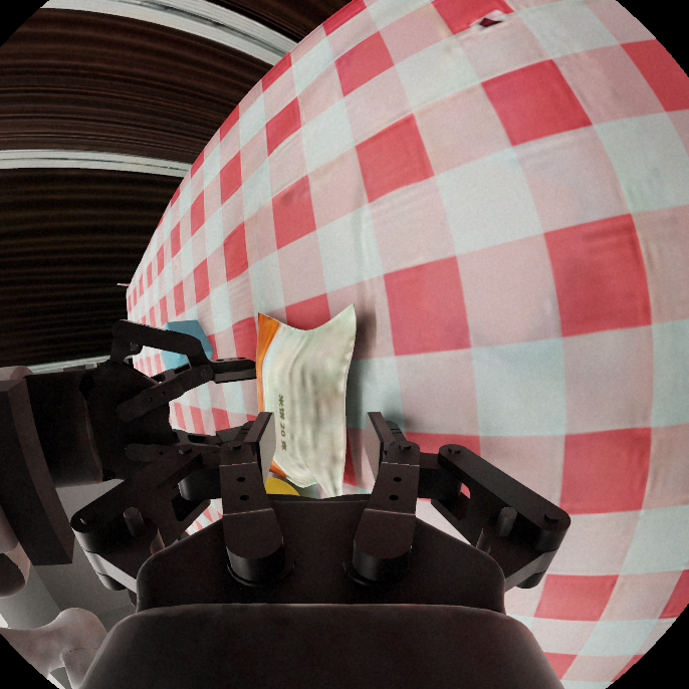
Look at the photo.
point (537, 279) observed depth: 0.103 meters.
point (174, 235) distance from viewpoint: 0.351 meters.
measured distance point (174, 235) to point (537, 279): 0.414 meters.
